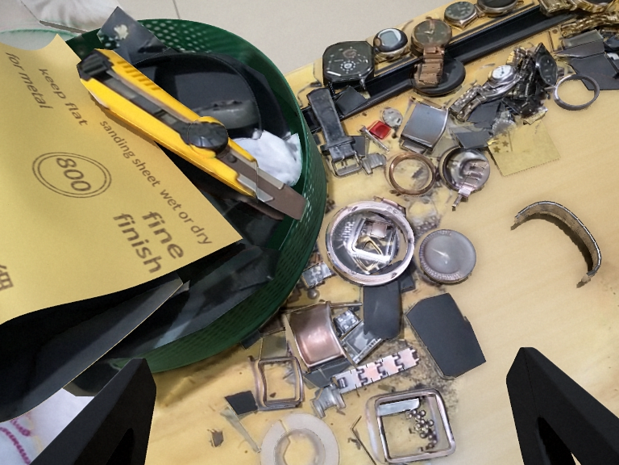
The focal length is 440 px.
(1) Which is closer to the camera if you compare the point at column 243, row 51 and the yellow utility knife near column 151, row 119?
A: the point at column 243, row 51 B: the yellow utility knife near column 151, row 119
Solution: B
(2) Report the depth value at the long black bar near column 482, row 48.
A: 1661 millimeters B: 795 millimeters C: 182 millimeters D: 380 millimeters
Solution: D
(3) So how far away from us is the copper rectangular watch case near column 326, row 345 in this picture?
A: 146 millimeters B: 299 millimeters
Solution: B
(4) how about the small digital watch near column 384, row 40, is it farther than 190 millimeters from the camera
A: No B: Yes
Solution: B
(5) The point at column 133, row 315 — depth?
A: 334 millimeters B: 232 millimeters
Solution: B
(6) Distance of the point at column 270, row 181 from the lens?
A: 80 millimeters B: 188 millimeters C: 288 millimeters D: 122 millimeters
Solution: C
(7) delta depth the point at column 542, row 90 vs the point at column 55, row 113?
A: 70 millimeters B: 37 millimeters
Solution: A
